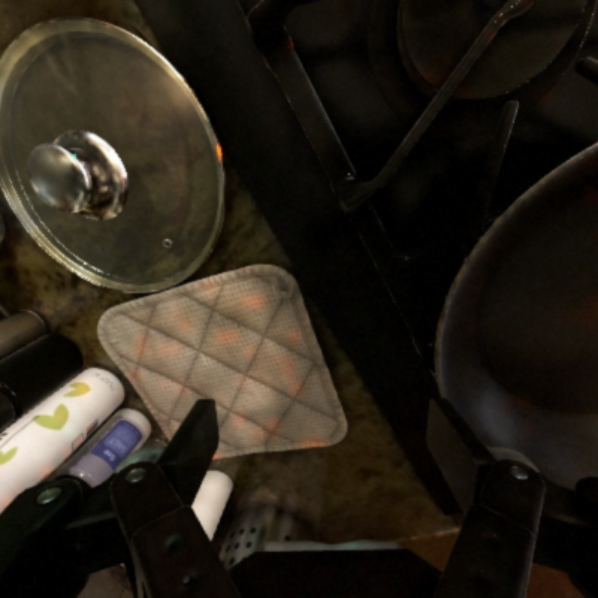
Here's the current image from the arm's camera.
**Compare the quilted pot holder seen at <283, 392> and the dark spice jar seen at <38, 361>: which is nearer the fingertips?**
the quilted pot holder

**how much distance between gripper fingers and the glass pot lid seen at <90, 97>**
246 millimeters

**Is the white bottle seen at <45, 440> sitting left or right of the fingertips?**
left

**Along the gripper's pointing direction, would the grate seen at <444, 254> lie beyond a 50 millimeters advance? Return a boolean.**
true

